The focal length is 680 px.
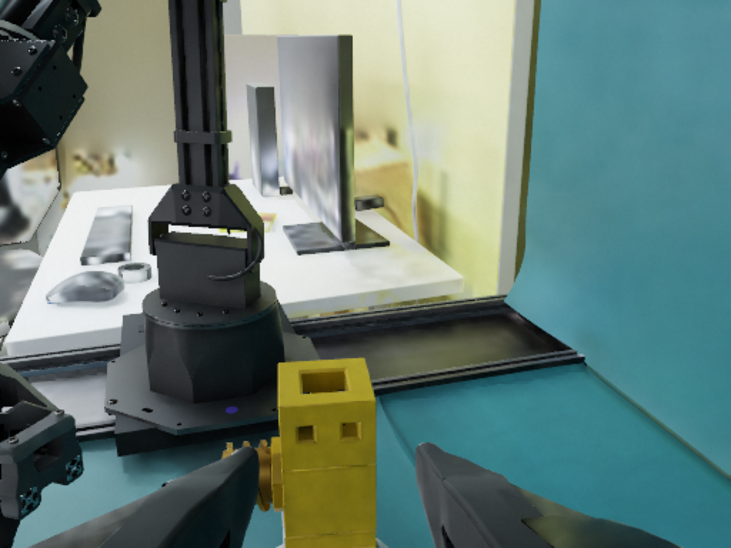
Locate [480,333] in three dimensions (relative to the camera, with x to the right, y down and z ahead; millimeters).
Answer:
(143, 74, 841)

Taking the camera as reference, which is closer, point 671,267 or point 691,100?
point 691,100

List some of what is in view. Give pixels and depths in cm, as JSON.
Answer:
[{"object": "tape roll", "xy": [140, 271], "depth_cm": 107.1}, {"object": "monitor", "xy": [306, 163], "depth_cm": 132.7}, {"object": "computer mouse", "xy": [113, 287], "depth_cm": 98.9}, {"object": "keyboard", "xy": [117, 241], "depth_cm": 123.5}]

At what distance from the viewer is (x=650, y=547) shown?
0.09 meters

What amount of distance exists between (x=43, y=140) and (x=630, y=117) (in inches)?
20.69

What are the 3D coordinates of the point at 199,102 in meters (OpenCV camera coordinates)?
(-0.140, -0.144, 0.569)

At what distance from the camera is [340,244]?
1.23m

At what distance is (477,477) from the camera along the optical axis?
12.8cm

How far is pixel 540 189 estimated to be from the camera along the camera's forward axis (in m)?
0.82

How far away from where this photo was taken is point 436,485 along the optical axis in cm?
13.5

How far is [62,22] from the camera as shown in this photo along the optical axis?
385 mm

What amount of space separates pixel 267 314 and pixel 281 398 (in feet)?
1.44

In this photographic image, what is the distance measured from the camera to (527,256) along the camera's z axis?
0.87 m

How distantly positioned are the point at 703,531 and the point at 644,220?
0.29m

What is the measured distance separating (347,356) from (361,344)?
0.04m

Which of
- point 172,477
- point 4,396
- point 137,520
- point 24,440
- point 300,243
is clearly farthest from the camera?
point 300,243

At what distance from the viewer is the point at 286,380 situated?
191mm

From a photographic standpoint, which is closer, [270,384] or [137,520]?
[137,520]
